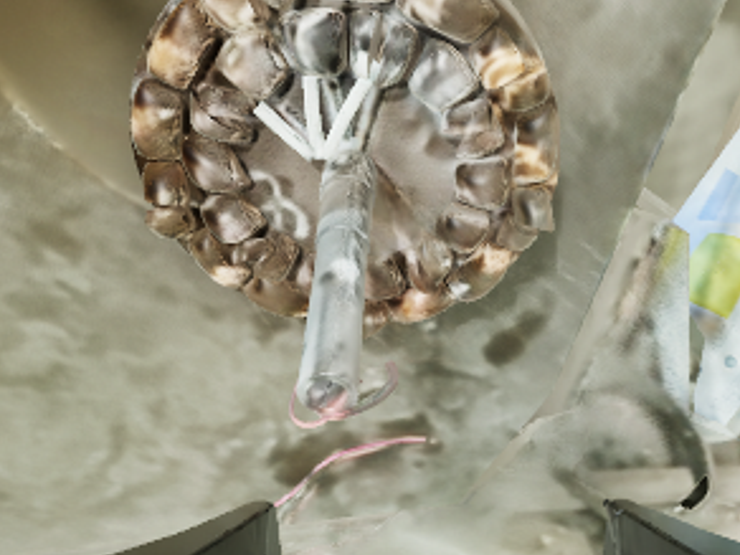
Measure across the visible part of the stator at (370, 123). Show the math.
True span ~ 13.7 cm
Endpoints: (192, 256), (519, 13)
Span in pixels = sqrt((519 - 192)**2 + (256 - 13)**2) = 407 px
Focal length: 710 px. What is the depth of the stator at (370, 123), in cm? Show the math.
Depth = focal length * true span / span in pixels = 710 * 13.7 / 407 = 23.9 cm
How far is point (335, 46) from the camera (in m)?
0.204
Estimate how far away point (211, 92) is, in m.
0.215
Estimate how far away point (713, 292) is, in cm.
81.5
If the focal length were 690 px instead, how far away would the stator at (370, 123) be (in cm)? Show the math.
Depth = focal length * true span / span in pixels = 690 * 13.7 / 407 = 23.2 cm
